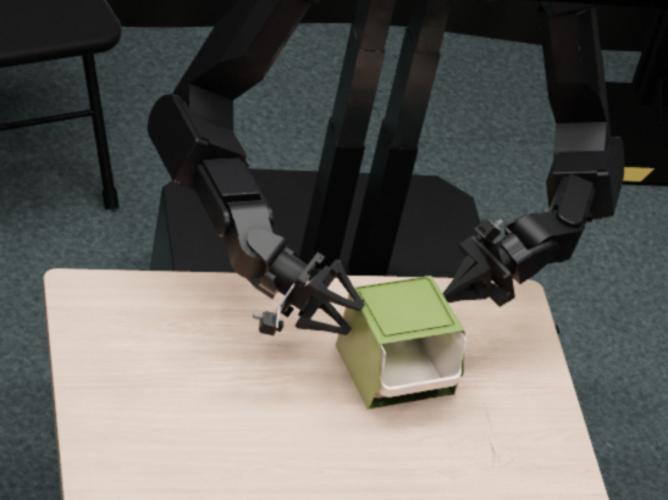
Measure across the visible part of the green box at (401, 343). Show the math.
Physical span ≈ 18.4 cm
Endpoints: (390, 281), (411, 401)
Apparent span = √((411 - 390)² + (401 - 281)²) = 122 px
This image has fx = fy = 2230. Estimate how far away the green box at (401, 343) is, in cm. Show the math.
Distance = focal length · physical span / apparent span = 2230 · 18.4 / 122 = 336.3 cm
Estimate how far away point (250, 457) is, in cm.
321.6
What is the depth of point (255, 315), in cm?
325.3
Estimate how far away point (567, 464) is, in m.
3.343
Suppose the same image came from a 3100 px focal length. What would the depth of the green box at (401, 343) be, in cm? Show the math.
Distance = focal length · physical span / apparent span = 3100 · 18.4 / 122 = 467.5 cm
